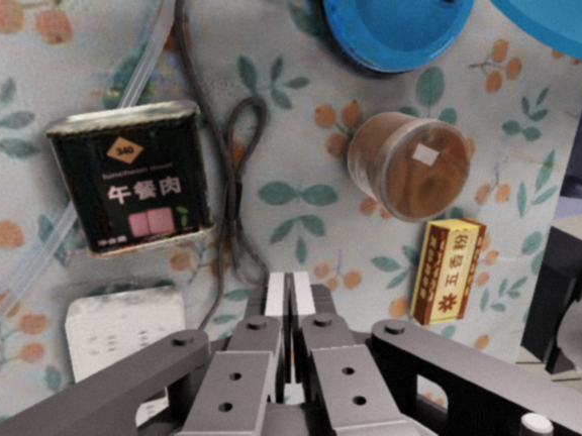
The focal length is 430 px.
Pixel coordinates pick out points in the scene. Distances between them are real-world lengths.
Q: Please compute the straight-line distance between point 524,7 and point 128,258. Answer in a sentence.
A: Point 524,7 and point 128,258 sit about 32.9 cm from each other.
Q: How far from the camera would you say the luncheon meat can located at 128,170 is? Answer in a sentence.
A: From the viewpoint of this photo, the luncheon meat can located at 128,170 is 28.3 cm away.
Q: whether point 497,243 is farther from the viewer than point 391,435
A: yes
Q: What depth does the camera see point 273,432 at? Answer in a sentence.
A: The depth of point 273,432 is 7.8 cm.
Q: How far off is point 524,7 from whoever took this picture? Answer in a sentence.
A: The distance between the lens and point 524,7 is 11.7 cm.
